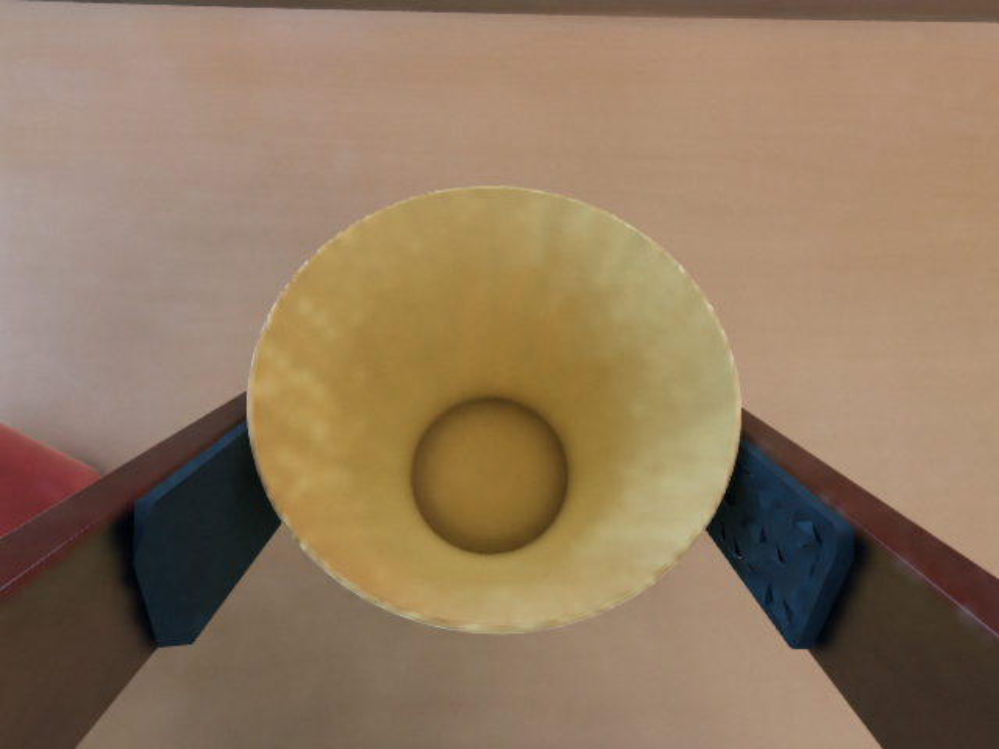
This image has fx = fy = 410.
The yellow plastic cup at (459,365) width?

3.0 inches

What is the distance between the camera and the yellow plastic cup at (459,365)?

5.1 inches

